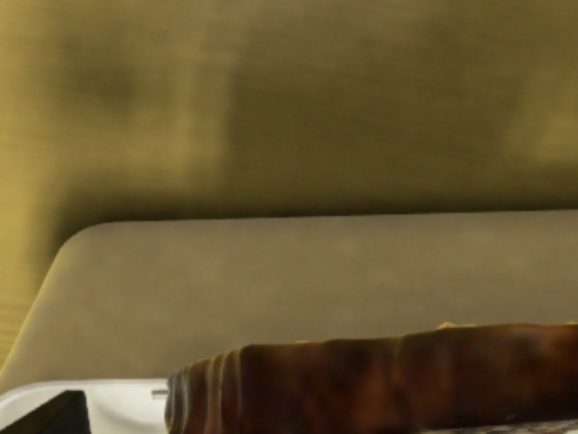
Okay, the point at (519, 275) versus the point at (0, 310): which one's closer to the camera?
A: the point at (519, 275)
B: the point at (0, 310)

A: the point at (519, 275)

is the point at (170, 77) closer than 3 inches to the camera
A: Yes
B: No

B: No

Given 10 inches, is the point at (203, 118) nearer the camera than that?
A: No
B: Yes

B: Yes

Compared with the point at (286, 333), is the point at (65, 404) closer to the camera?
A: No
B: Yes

B: Yes

